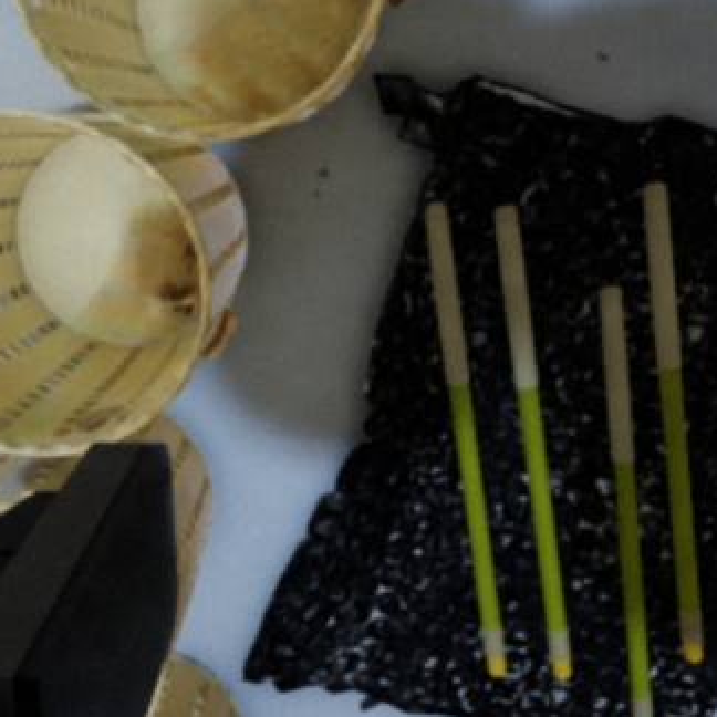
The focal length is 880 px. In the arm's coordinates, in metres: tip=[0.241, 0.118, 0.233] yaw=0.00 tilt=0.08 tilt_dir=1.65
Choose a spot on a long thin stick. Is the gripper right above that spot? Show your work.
Long thin stick: at (616, 321)
Where the gripper would land: (393, 245)
Offset right in the picture: about 0.076 m
Offset up in the picture: about -0.026 m
Picture right, in the arm's axes = (cos(yaw), sin(yaw)) = (cos(0.00), sin(0.00)) = (1.000, 0.000)
Picture up, in the arm's axes = (-sin(yaw), cos(yaw)) = (0.000, 1.000)
Move = offset right * picture right + offset up * picture up = 0.076 * (1.000, 0.000) + (-0.026) * (0.000, 1.000) = (0.076, -0.026) m
Target = tip + move = (0.241, 0.118) + (0.076, -0.026) = (0.317, 0.092) m
Length of the move = sqrt(0.076^2 + (-0.026)^2) = 0.080 m
Lined up (within 0.02 m)? 0.080 >= 0.02, so no
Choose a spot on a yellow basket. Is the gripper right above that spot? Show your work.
Yellow basket: at (268, 49)
Where the gripper would land: (393, 245)
Offset right in the picture: about -0.041 m
Offset up in the picture: about 0.065 m
Picture right, in the arm's axes = (cos(yaw), sin(yaw)) = (cos(0.00), sin(0.00)) = (1.000, 0.000)
Picture up, in the arm's axes = (-sin(yaw), cos(yaw)) = (0.000, 1.000)
Move = offset right * picture right + offset up * picture up = -0.041 * (1.000, 0.000) + 0.065 * (0.000, 1.000) = (-0.041, 0.065) m
Target = tip + move = (0.241, 0.118) + (-0.041, 0.065) = (0.200, 0.183) m
Length of the move = sqrt((-0.041)^2 + 0.065^2) = 0.077 m
Lined up (within 0.02 m)? 0.077 >= 0.02, so no
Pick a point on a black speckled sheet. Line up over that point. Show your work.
Black speckled sheet: at (357, 594)
Where the gripper would land: (393, 245)
Offset right in the picture: about -0.013 m
Offset up in the picture: about -0.128 m
Picture right, in the arm's axes = (cos(yaw), sin(yaw)) = (cos(0.00), sin(0.00)) = (1.000, 0.000)
Picture up, in the arm's axes = (-sin(yaw), cos(yaw)) = (0.000, 1.000)
Move = offset right * picture right + offset up * picture up = -0.013 * (1.000, 0.000) + (-0.128) * (0.000, 1.000) = (-0.013, -0.128) m
Target = tip + move = (0.241, 0.118) + (-0.013, -0.128) = (0.228, -0.010) m
Length of the move = sqrt((-0.013)^2 + (-0.128)^2) = 0.129 m
Lined up before moving (within 0.02 m)? 0.129 >= 0.02, so no
